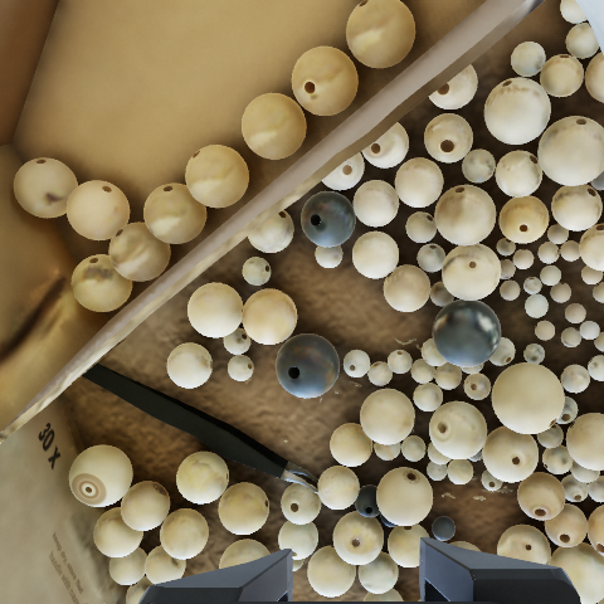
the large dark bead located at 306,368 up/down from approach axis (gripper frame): 36 millimeters up
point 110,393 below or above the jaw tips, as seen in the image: Above
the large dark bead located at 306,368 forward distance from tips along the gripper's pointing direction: 97 millimeters
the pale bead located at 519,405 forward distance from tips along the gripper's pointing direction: 84 millimeters
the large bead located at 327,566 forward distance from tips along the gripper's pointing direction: 124 millimeters
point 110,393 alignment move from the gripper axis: 121 millimeters to the left, 12 millimeters up
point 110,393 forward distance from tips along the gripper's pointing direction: 146 millimeters
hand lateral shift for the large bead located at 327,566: 13 millimeters to the left
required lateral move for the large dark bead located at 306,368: Left
